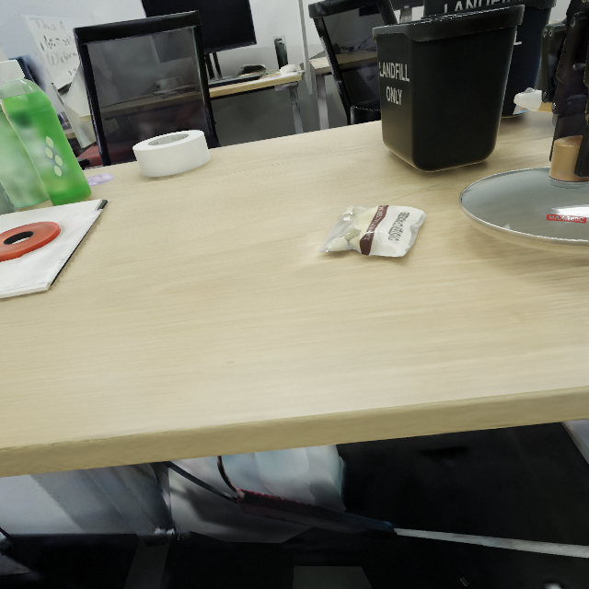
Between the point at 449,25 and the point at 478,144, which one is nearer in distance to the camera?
the point at 449,25

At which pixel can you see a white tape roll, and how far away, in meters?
(168, 156), 0.690 meters

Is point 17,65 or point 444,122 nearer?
point 444,122

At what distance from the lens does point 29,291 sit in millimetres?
399

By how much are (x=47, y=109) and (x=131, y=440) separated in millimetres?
578

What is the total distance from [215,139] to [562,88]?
1.736 meters

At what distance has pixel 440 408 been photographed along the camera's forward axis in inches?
8.47

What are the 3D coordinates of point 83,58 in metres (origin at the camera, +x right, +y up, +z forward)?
(-0.698, 0.780, 1.286)

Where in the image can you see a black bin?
(426,58)

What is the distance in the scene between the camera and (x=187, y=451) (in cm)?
23.6

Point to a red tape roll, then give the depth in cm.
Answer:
(42, 233), 50.5 cm

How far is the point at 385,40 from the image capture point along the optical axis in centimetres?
50.2

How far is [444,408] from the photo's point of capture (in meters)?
0.215

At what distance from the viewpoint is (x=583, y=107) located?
308 mm

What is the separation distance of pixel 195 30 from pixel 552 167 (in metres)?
1.590

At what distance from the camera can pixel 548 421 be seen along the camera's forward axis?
0.222 meters

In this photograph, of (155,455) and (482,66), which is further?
(482,66)

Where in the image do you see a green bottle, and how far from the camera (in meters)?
(52, 160), 0.610 meters

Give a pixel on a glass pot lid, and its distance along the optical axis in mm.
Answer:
(518, 211), 304 mm

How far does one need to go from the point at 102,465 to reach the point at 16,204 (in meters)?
0.635

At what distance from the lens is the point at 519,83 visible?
0.618m

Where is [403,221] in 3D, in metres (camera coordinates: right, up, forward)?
(0.104, 0.070, 0.372)
